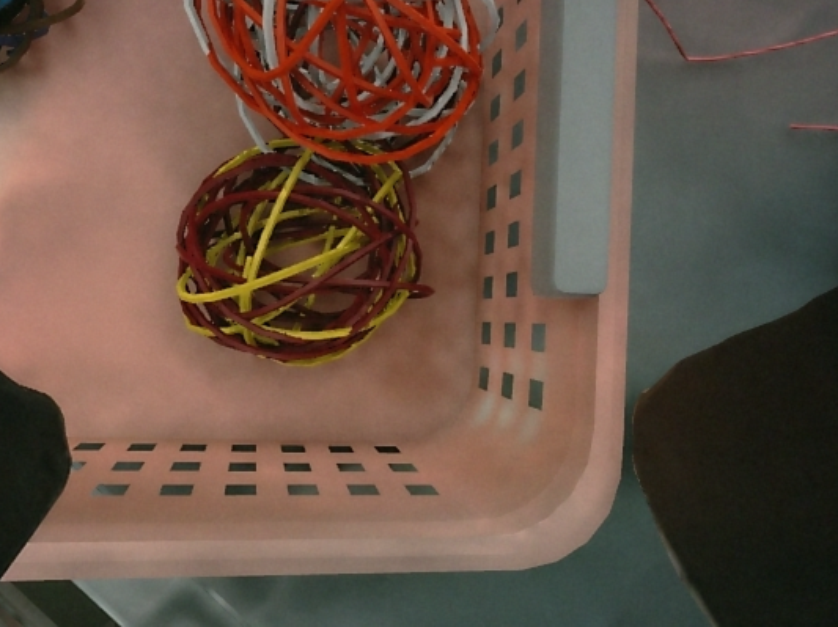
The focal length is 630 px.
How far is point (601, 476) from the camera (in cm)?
14.5
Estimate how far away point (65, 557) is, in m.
0.127
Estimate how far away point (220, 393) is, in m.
0.209
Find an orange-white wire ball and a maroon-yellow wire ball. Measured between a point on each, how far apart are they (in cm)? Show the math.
Orange-white wire ball: pixel (387, 93), depth ≈ 16.1 cm
Maroon-yellow wire ball: pixel (371, 311), depth ≈ 18.2 cm
Difference in the image plane ≈ 5.7 cm
Depth difference = 18.2 − 16.1 = 2.1 cm
Total distance = √(difference in the image plane² + depth difference²) = √(5.7² + 2.1²) = 6.1 cm
